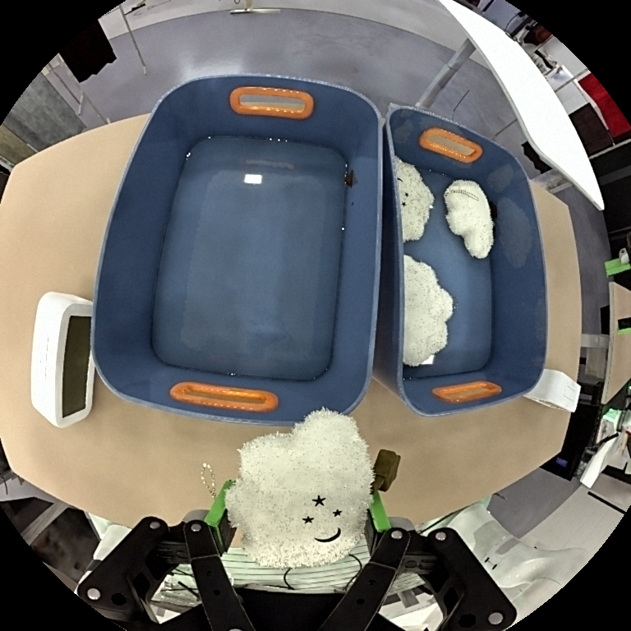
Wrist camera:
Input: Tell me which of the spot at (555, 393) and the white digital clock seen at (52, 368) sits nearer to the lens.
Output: the white digital clock seen at (52, 368)
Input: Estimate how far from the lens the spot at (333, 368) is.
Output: 0.227 metres
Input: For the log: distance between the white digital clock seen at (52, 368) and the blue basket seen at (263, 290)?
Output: 0.227 metres
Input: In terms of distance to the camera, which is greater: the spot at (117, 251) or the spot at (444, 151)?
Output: the spot at (444, 151)
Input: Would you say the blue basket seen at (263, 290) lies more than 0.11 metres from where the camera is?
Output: yes
